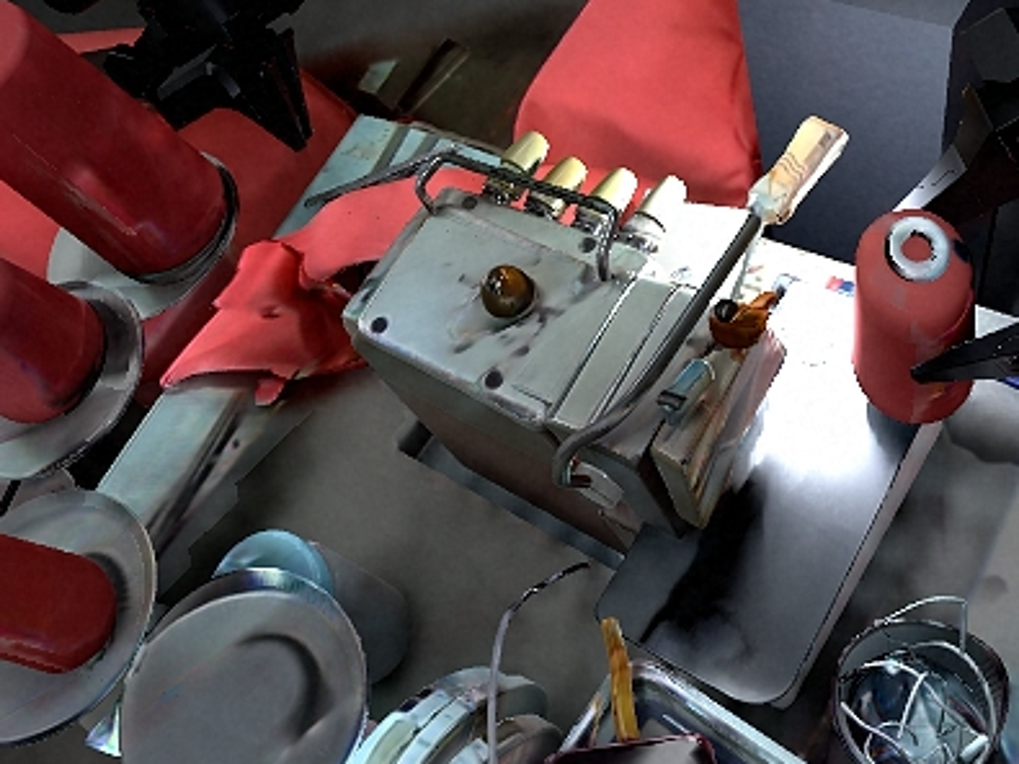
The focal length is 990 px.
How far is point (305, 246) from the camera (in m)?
0.783
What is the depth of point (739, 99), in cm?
97.9
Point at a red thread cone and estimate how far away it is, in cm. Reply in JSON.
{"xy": [909, 329], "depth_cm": 39.2}
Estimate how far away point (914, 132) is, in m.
0.654
